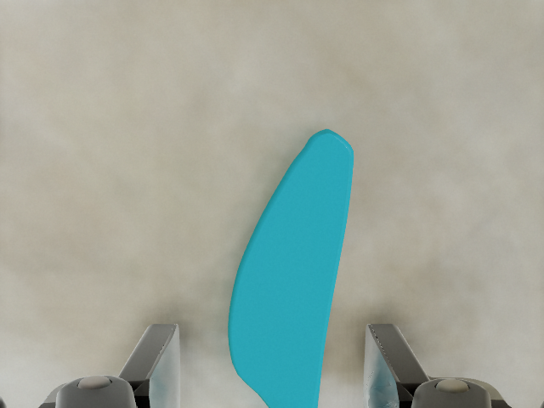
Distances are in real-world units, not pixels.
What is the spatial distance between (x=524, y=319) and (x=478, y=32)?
0.230 ft

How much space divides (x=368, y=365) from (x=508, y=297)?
3.7 centimetres

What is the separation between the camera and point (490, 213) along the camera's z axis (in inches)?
5.44

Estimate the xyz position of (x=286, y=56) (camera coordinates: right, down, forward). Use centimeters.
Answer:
(0.3, -2.8, 12.2)

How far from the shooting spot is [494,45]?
12.1 cm

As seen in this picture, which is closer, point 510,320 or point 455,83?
point 455,83

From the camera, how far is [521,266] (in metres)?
0.145

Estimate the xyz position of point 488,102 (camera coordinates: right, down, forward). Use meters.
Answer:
(0.042, -0.020, 0.126)

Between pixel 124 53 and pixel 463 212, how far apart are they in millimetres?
77

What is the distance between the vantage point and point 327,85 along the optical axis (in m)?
0.125

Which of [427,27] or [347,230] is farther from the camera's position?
[347,230]

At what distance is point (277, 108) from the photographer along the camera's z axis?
0.127m

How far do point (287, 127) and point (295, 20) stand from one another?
0.069ft

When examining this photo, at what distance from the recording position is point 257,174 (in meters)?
0.134

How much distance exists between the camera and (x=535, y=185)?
135 millimetres

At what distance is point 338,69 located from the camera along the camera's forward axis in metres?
0.123
